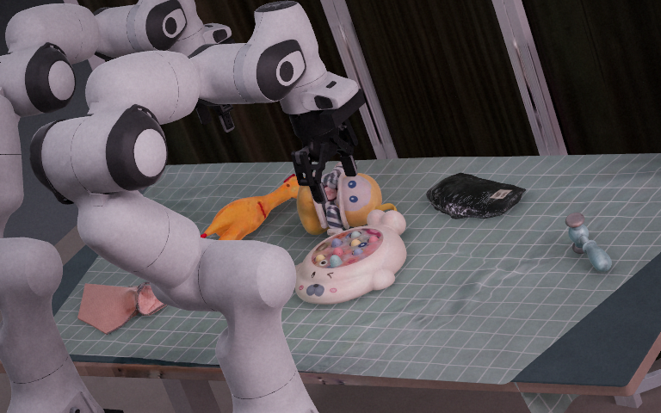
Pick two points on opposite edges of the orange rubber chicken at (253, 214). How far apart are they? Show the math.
Actual size ≈ 6.5 cm
Opposite edges: (242, 197), (260, 224)
Size in pixels = √((260 − 242)² + (224 − 197)²) = 32 px
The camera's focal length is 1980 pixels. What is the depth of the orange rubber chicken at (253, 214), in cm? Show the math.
Depth = focal length × actual size / size in pixels = 1980 × 6.5 / 32 = 402.2 cm
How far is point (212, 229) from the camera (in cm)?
391.6
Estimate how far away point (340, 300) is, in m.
3.572
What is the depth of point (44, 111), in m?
3.366
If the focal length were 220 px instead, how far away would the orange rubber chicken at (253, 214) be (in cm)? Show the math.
Depth = focal length × actual size / size in pixels = 220 × 6.5 / 32 = 44.7 cm
